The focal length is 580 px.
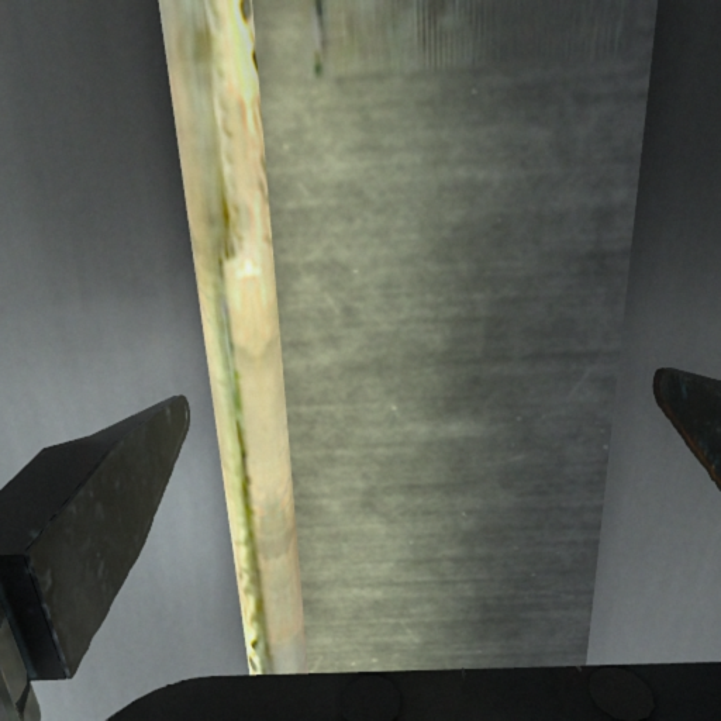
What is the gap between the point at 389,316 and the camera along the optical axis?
12.8 centimetres

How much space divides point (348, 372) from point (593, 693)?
94 mm

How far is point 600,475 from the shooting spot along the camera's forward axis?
0.470 feet

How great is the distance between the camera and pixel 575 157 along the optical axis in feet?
0.381

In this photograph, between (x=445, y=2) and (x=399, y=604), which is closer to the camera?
(x=445, y=2)

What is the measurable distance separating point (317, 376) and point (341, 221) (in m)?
0.036

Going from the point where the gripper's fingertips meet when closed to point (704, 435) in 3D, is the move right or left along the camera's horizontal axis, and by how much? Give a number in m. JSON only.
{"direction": "right", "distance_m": 0.050}

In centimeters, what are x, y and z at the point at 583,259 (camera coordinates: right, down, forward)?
(4.8, -2.1, 12.4)

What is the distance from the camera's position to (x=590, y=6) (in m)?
0.106

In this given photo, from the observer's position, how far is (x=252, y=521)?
14.1 centimetres

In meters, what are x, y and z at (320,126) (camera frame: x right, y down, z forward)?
(-0.008, -0.046, 0.114)

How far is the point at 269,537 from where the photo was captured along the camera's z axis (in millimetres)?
143

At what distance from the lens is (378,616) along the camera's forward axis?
0.161m

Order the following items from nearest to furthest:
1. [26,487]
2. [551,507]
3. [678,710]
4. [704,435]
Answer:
1. [678,710]
2. [26,487]
3. [704,435]
4. [551,507]

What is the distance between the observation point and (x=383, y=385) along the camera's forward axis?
13.5 centimetres

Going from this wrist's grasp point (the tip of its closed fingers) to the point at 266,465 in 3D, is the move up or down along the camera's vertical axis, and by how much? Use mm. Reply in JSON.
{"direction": "down", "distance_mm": 22}

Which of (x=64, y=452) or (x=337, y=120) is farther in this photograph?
(x=337, y=120)

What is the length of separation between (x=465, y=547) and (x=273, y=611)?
2.08 inches

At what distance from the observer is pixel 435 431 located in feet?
0.456

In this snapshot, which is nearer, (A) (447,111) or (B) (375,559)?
(A) (447,111)

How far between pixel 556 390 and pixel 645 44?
7.2cm

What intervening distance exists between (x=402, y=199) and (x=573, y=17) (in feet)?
0.147

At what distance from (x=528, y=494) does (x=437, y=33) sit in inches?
4.16

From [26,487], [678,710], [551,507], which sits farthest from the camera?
[551,507]

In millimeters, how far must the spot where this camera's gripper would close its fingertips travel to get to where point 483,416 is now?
19

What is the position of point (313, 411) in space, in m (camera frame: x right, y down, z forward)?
(-0.011, 0.012, 0.138)

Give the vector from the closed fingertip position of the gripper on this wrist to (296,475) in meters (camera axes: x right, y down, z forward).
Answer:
(-0.029, 0.026, 0.008)
